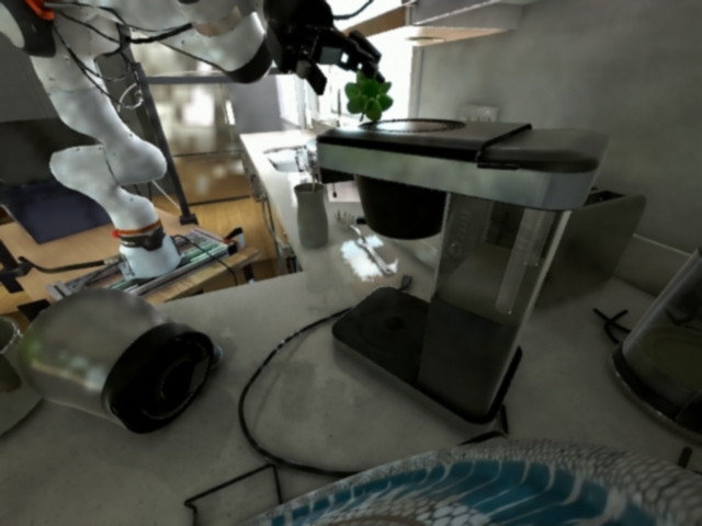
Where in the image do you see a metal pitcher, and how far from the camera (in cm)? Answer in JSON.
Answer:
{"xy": [306, 221], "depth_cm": 76.1}

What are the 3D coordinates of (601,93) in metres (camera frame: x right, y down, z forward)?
(0.529, -0.358, 0.618)

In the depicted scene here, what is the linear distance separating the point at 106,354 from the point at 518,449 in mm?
412

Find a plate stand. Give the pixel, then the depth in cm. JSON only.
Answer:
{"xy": [189, 503], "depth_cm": 29.9}

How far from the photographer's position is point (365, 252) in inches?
30.67

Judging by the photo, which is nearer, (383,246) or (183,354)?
(183,354)

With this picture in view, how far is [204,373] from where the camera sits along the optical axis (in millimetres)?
427

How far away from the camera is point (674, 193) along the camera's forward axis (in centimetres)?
54.7

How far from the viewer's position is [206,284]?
99.9 cm

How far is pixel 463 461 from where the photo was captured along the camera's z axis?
224 mm

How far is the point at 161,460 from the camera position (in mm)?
356

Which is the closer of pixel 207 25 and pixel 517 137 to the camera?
pixel 517 137

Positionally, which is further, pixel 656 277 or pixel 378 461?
pixel 656 277

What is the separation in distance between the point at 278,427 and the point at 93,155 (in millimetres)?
838

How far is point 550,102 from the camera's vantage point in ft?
2.36

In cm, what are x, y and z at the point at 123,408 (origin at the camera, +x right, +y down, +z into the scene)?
(-26.9, 17.2, 34.7)

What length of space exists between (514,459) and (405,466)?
0.12 metres

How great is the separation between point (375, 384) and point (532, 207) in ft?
1.09

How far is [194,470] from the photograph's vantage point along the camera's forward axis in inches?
13.63

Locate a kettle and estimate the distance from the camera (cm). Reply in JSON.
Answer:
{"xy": [64, 345], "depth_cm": 33.9}
